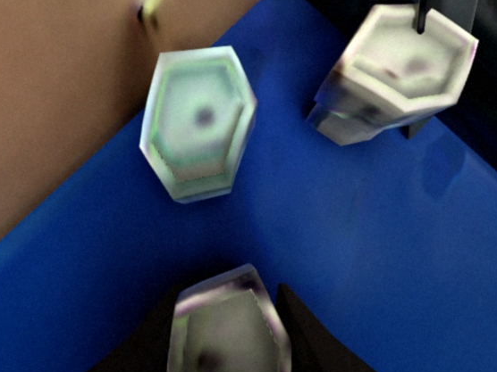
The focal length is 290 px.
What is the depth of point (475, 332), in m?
0.141
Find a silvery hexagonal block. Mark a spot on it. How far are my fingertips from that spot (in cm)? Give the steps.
Where the fingertips would meet: pixel (231, 296), depth ≈ 10.6 cm
Silvery hexagonal block: pixel (228, 361), depth ≈ 8.5 cm
Forward = object depth - fingertip depth = 8.5 - 10.6 = -2.1 cm
Right of the fingertips ≈ 0.0 cm
Down from the fingertips ≈ 1.2 cm
Distance = √(forward² + right² + down²) = √((-2.1)² + 0.0² + 1.2²) = 2.4 cm
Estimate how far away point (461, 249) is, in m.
0.146
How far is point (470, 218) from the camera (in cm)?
14.8
